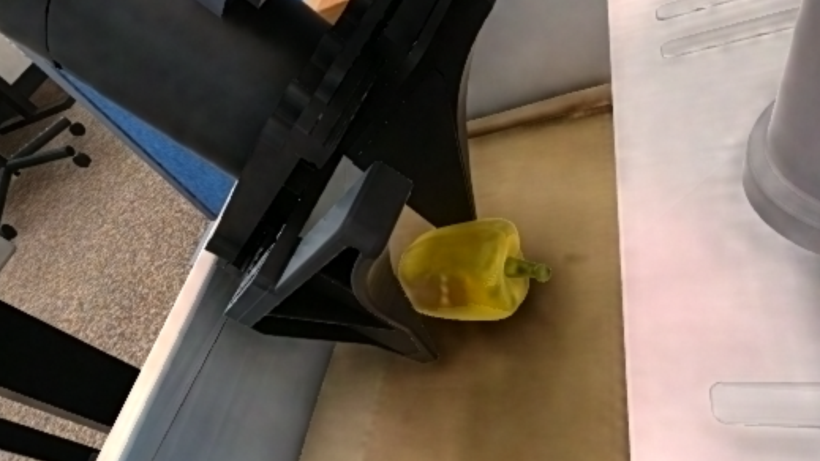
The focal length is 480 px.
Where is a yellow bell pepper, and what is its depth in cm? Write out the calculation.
Pixel: (482, 272)
Edges: (464, 222), (484, 320)
Size in the image = sqrt((484 - 464)^2 + (320 - 222)^2) = 100 px
True size ≈ 4.3 cm
Distance from the camera = focal length * true size / size in the image = 480 * 4.3 / 100 = 20.6 cm
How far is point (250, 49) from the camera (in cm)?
12.4
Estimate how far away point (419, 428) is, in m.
0.207
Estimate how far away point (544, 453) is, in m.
0.180
